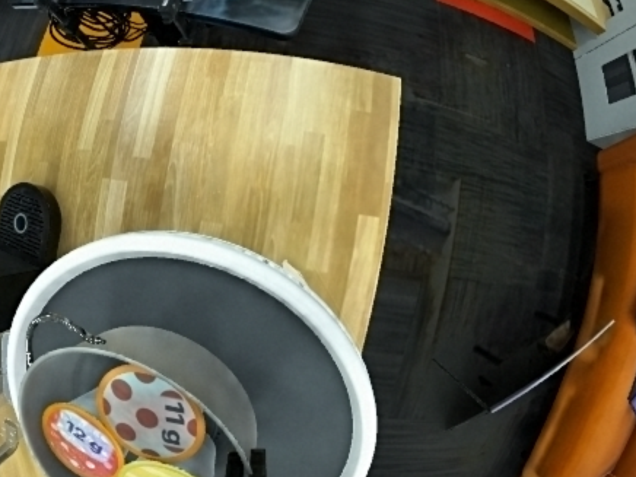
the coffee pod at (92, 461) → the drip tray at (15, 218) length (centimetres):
40.3
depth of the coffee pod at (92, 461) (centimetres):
10.7
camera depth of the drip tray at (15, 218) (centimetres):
31.6
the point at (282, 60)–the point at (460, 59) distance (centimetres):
117.2
